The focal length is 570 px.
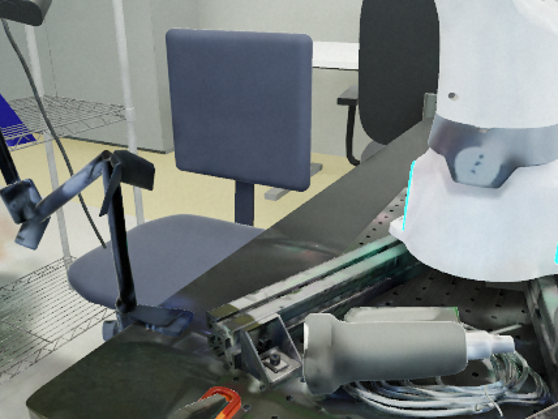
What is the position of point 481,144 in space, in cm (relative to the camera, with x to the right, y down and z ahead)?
(17.4, -5.6, 49.3)

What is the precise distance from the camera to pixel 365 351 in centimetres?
43.8

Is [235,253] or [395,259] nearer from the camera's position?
[395,259]

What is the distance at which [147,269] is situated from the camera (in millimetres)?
1297

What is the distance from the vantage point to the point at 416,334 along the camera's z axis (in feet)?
1.440

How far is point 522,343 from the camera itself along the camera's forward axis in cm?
52.2

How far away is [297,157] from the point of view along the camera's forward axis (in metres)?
1.424

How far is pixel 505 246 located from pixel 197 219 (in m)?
1.139

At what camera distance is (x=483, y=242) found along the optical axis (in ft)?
1.692

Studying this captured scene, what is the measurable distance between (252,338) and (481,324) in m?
0.230

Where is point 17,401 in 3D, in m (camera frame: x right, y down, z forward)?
(-0.735, 0.539, 1.590)

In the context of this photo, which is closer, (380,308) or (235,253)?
(380,308)

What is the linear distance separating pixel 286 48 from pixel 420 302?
0.895 metres

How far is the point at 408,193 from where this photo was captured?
23.14 inches

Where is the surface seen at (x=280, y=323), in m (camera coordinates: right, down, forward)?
(0.002, 0.098, 0.492)

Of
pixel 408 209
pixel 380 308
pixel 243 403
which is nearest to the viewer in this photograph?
pixel 243 403

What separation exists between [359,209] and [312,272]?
0.317 metres

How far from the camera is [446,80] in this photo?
1.671 feet

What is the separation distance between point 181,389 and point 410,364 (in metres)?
0.192

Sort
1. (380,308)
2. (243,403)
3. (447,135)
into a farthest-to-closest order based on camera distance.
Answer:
(447,135) > (380,308) > (243,403)

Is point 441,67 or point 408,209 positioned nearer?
point 441,67

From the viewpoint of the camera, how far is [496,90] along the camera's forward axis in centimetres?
47.5

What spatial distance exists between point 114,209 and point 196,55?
3.302 feet
